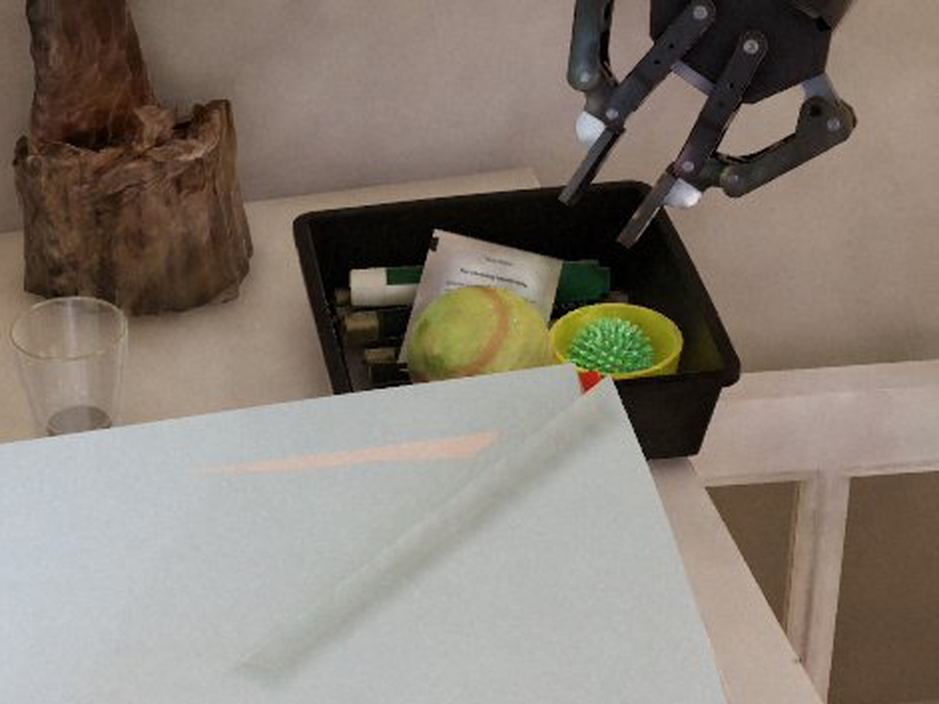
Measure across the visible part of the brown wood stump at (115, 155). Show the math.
True size ≈ 10.7 cm
Endpoints: (14, 166), (236, 144)
Size in pixels = √((236 − 14)² + (166 − 144)²) = 223 px
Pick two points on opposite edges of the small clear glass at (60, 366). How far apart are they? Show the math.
True size ≈ 4.7 cm
Endpoints: (18, 372), (127, 357)
Size in pixels = √((127 − 18)² + (372 − 357)²) = 110 px
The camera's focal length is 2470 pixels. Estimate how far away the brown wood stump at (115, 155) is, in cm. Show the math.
Depth = focal length × true size / size in pixels = 2470 × 10.7 / 223 = 118.5 cm
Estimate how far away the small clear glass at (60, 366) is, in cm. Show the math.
Depth = focal length × true size / size in pixels = 2470 × 4.7 / 110 = 105.5 cm
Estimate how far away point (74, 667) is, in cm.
77.0
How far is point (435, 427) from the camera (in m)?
0.85
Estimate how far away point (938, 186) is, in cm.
134.2
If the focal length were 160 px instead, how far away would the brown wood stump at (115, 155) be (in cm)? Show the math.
Depth = focal length × true size / size in pixels = 160 × 10.7 / 223 = 7.7 cm
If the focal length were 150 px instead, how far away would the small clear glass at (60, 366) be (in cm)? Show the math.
Depth = focal length × true size / size in pixels = 150 × 4.7 / 110 = 6.4 cm
